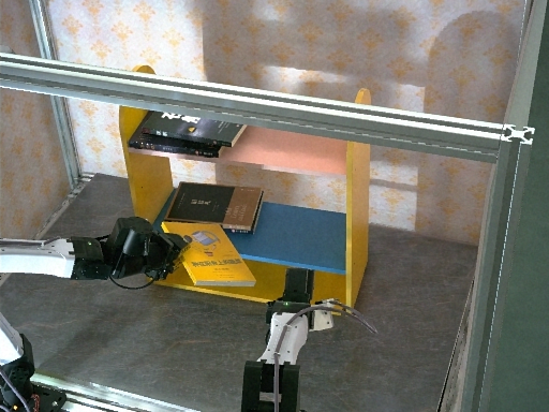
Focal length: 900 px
Question: Estimate the distance from the camera to the surface at (x=392, y=337).
Answer: 2.03m

Question: Determine whether the yellow book @ (x=209, y=244) is positioned at a distance of less than 3.7m from the camera. Yes or no?
Answer: yes

Question: i need the depth for the surface at (x=371, y=218)
Answer: 2.35m

Question: I'd like the distance from the camera to the surface at (x=468, y=38).
Answer: 1.95m

Question: Give me the depth of the surface at (x=375, y=9).
Answer: 1.98m

